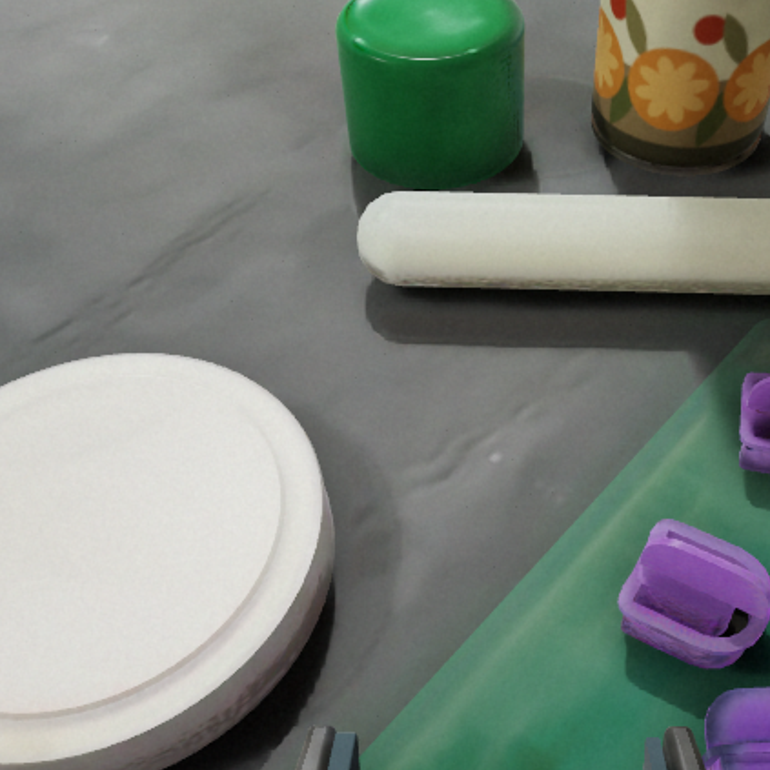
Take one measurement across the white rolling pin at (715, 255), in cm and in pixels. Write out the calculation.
Actual size ≈ 2.5 cm
Endpoints: (715, 292), (717, 198)
Size in pixels = √((717 − 715)² + (292 − 198)²) = 94 px
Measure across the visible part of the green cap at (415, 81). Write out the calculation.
Actual size ≈ 5.6 cm
Endpoints: (342, 81), (524, 81)
Size in pixels = 524 − 342 = 182 px
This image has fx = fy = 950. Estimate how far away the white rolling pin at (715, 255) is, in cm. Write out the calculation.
Depth = focal length × actual size ÷ size in pixels = 950 × 2.5 ÷ 94 = 25.3 cm
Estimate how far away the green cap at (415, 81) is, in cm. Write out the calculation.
Depth = focal length × actual size ÷ size in pixels = 950 × 5.6 ÷ 182 = 29.2 cm
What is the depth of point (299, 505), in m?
0.204
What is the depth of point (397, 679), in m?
0.197
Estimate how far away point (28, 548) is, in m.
0.197
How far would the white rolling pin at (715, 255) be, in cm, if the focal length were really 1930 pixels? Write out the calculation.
Depth = focal length × actual size ÷ size in pixels = 1930 × 2.5 ÷ 94 = 51.3 cm
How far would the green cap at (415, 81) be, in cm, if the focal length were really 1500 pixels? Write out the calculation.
Depth = focal length × actual size ÷ size in pixels = 1500 × 5.6 ÷ 182 = 46.2 cm
